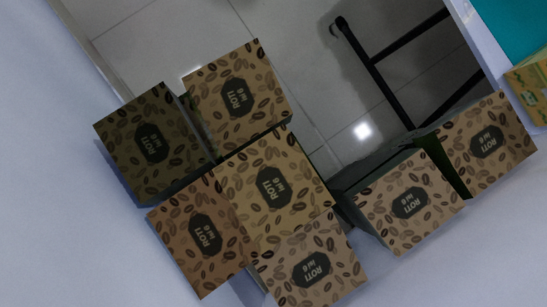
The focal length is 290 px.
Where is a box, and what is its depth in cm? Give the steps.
Pixel: (471, 158)
Edge pixels: (454, 111), (498, 179)
Size in pixels = √((498 - 454)² + (179 - 111)²) = 81 px
Real size ≈ 13.6 cm
Distance from the camera = focal length · real size / size in pixels = 290 · 13.6 / 81 = 48.7 cm
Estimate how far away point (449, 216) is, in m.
0.465
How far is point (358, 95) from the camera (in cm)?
88.1
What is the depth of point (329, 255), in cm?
44.8
